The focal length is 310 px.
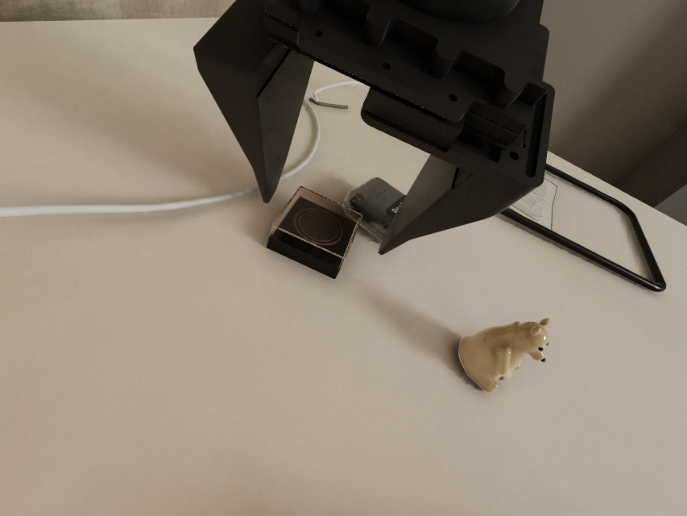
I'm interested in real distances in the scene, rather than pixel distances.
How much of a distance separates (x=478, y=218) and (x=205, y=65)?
10.8cm

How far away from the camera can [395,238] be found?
0.496 ft

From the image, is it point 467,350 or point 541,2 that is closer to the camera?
point 541,2

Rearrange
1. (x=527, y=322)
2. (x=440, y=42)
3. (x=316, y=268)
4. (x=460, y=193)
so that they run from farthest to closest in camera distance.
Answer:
(x=316, y=268) → (x=527, y=322) → (x=460, y=193) → (x=440, y=42)

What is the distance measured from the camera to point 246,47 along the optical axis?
0.098 meters

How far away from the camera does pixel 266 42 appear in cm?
10.1

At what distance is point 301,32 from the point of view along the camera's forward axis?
81 mm

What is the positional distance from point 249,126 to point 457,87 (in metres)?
0.074

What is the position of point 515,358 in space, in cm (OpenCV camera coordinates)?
(7.6, 4.5, 14.1)

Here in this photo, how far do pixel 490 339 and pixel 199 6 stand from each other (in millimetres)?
477

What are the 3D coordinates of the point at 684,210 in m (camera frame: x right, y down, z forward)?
(1.448, -0.207, 1.371)

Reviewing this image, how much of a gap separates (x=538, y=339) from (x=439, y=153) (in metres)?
0.091

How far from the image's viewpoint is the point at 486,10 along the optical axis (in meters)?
0.086

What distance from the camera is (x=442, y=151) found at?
0.315 ft

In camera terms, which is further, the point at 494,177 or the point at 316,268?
the point at 316,268

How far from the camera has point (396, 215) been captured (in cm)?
16.5

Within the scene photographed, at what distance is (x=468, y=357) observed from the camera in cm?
15.4
